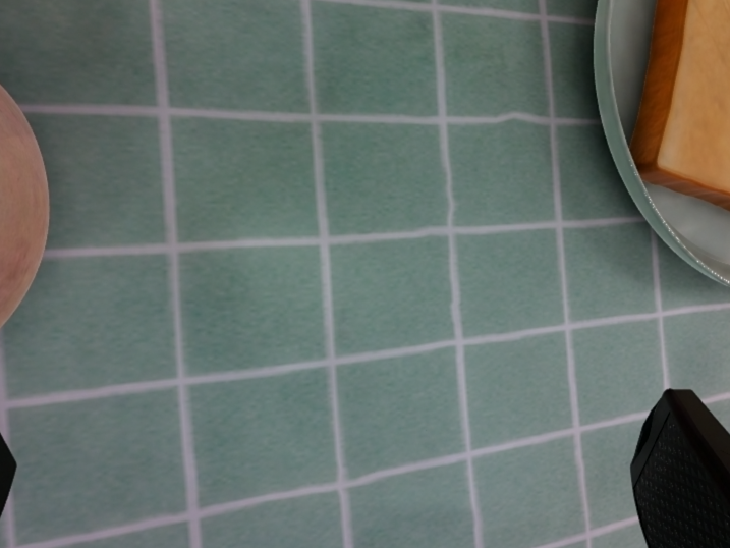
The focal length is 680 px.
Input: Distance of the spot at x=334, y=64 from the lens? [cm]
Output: 22.0cm
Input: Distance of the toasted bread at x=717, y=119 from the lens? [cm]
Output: 25.5cm
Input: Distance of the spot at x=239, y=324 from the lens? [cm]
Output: 20.5cm
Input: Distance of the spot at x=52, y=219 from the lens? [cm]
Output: 18.4cm
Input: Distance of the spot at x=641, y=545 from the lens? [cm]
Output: 26.5cm
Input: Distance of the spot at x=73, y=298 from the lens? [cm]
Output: 18.7cm
